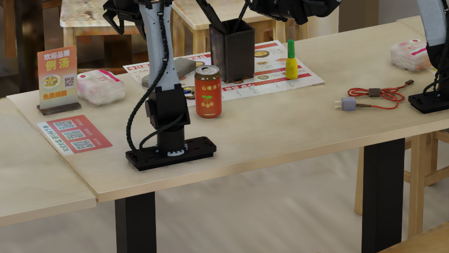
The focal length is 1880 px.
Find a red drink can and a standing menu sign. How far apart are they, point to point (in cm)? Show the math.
Red drink can: pixel (206, 87), depth: about 439.5 cm
Standing menu sign: pixel (50, 90), depth: about 448.4 cm
Gap in the image plane: about 36.9 cm
Depth gap = 448.4 - 439.5 = 8.9 cm
Total distance = sqrt(gap in the image plane^2 + depth gap^2) = sqrt(36.9^2 + 8.9^2) = 38.0 cm
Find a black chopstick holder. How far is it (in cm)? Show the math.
Pixel: (223, 50)
Edges: (231, 19), (235, 81)
Size in pixels = sqrt((235 - 231)^2 + (81 - 19)^2) = 62 px
Real size: about 15.7 cm
Distance from the camera = focal length * real size / size in pixels = 1880 * 15.7 / 62 = 476.1 cm
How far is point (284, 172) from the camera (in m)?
5.88
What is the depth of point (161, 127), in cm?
418.3
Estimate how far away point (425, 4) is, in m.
4.36
